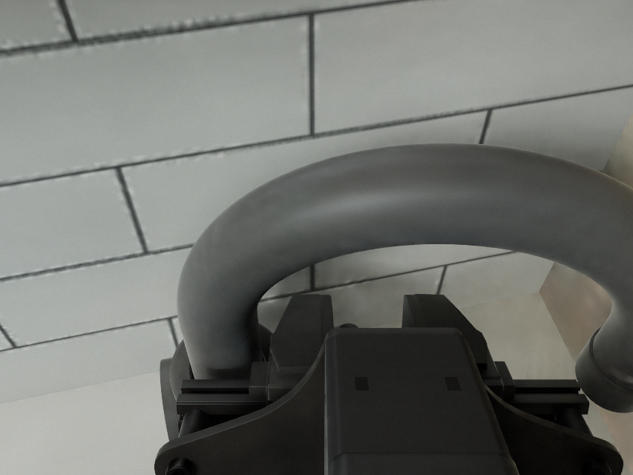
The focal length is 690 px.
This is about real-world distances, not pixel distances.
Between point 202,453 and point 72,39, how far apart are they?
0.090m

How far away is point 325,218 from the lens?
0.132m

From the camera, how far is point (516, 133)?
0.196 meters

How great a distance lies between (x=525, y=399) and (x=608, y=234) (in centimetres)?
5.4

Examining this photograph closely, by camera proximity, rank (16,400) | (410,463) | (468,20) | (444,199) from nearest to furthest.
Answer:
(410,463), (444,199), (468,20), (16,400)

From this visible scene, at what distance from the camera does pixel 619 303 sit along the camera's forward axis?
0.151 m

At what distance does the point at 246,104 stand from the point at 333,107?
0.073 ft

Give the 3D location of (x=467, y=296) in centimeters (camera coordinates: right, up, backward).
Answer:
(5.8, -2.3, -26.7)

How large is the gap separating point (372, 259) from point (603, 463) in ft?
0.333

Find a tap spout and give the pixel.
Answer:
(486, 179)

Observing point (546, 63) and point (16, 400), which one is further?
point (16, 400)

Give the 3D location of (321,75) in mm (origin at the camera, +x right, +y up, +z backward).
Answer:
(1, 38, -162)

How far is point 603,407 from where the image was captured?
0.186m

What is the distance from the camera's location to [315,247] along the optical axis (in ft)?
0.446

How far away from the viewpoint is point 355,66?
0.533 feet

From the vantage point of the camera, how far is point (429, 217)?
0.127m

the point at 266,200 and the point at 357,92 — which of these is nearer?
the point at 266,200

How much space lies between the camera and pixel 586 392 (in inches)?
7.41
